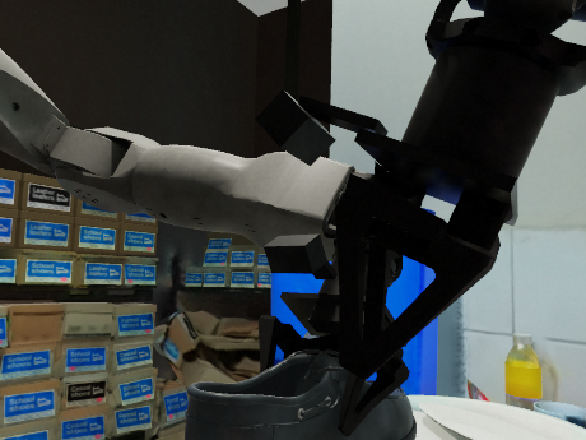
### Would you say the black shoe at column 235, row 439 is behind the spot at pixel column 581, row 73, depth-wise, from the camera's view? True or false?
True.

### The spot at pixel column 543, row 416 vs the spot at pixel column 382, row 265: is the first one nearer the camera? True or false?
False.

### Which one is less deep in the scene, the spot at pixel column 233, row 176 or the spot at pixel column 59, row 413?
The spot at pixel column 233, row 176.

